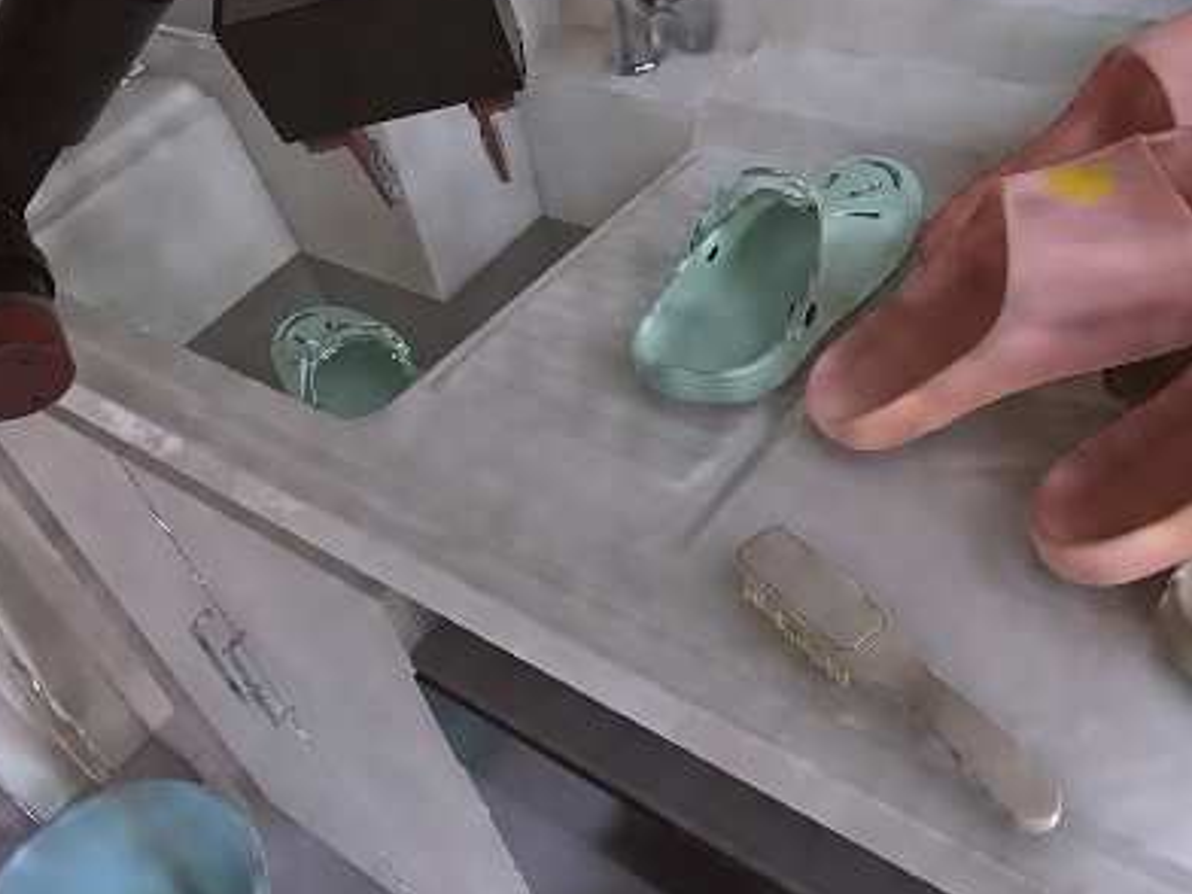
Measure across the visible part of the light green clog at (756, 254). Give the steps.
True size ≈ 10.3 cm
Edges: (708, 206), (829, 327)
Size in the image = √((829 − 708)² + (327 − 206)²) = 171 px
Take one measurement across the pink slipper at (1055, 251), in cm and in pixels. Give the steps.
True size ≈ 9.8 cm
Edges: (1029, 173), (1096, 370)
Size in the image = √((1096 − 1029)² + (370 − 173)²) = 208 px
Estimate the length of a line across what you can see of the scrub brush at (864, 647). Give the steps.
True size ≈ 18.9 cm
Edges: (740, 544), (1061, 811)
Size in the image = √((1061 − 740)² + (811 − 544)²) = 418 px
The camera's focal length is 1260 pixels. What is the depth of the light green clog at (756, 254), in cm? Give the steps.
Distance = focal length × true size / size in the image = 1260 × 10.3 / 171 = 75.9 cm
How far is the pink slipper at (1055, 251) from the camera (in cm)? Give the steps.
Distance = focal length × true size / size in the image = 1260 × 9.8 / 208 = 59.4 cm
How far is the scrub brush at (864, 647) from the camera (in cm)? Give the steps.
Distance = focal length × true size / size in the image = 1260 × 18.9 / 418 = 57.0 cm
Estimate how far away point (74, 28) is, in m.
0.537
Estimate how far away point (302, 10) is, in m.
0.620
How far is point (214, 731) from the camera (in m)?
1.576
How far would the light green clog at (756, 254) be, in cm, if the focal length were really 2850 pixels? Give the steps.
Distance = focal length × true size / size in the image = 2850 × 10.3 / 171 = 171.7 cm
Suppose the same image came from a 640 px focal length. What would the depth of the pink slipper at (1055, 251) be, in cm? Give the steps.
Distance = focal length × true size / size in the image = 640 × 9.8 / 208 = 30.2 cm
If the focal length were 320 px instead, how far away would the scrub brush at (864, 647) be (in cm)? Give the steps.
Distance = focal length × true size / size in the image = 320 × 18.9 / 418 = 14.5 cm
